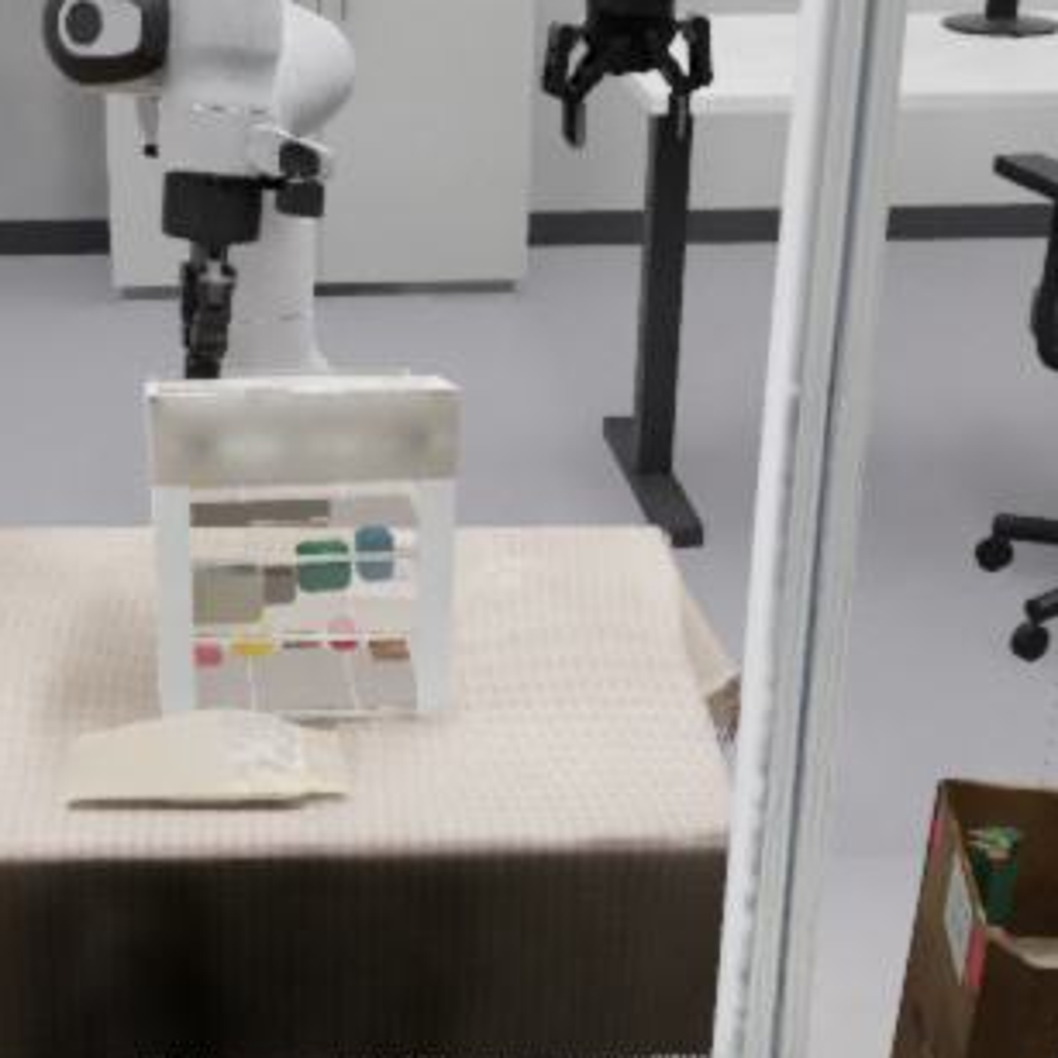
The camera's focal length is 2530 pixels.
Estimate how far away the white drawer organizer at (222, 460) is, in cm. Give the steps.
True span ≈ 26.3 cm
Opposite edges: (301, 369), (301, 720)
Span in the image = 720 - 369 = 351 px
Depth = focal length × true span / span in the image = 2530 × 26.3 / 351 = 189.6 cm
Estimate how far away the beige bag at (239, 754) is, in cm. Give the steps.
True span ≈ 18.9 cm
Opposite edges: (69, 757), (340, 753)
Span in the image = √((340 - 69)² + (757 - 753)²) = 271 px
Depth = focal length × true span / span in the image = 2530 × 18.9 / 271 = 176.4 cm
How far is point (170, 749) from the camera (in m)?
1.73
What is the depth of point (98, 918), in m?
1.68
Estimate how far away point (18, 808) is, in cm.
170.4
